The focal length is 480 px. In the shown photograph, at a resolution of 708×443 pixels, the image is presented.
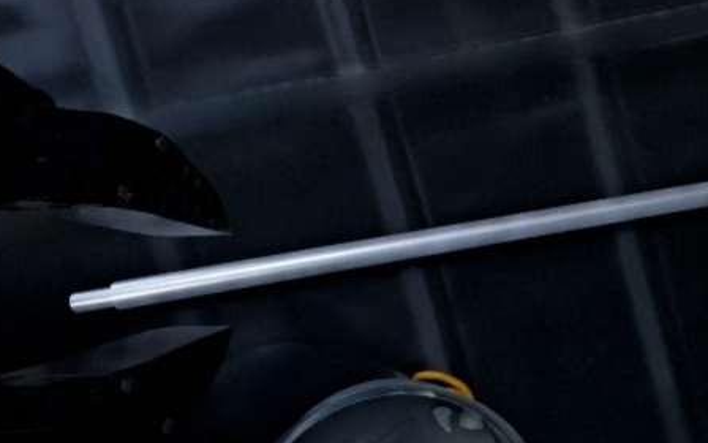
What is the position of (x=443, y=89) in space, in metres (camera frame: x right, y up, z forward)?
(0.053, 0.073, 0.277)

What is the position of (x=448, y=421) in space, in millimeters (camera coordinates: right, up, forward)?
(53, -111, 254)

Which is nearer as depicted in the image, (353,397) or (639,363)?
(353,397)

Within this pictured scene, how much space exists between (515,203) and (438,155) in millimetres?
52

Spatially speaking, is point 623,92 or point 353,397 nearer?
point 353,397

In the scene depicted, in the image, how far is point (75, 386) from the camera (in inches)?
4.68

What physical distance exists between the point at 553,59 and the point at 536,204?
0.085 meters

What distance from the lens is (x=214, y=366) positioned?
0.544 ft

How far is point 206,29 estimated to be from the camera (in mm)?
280

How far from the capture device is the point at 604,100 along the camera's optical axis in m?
0.277

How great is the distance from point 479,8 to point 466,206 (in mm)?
112

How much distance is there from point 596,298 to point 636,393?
0.063 meters

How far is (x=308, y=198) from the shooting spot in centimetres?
27.3

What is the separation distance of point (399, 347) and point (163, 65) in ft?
0.639

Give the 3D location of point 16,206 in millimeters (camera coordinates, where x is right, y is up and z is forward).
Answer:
(-77, 2, 126)

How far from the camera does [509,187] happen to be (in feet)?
0.894

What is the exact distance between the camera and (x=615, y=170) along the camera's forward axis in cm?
27.4

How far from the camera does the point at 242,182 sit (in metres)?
0.273

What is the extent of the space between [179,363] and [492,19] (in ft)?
0.799

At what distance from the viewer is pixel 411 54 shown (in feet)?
0.915
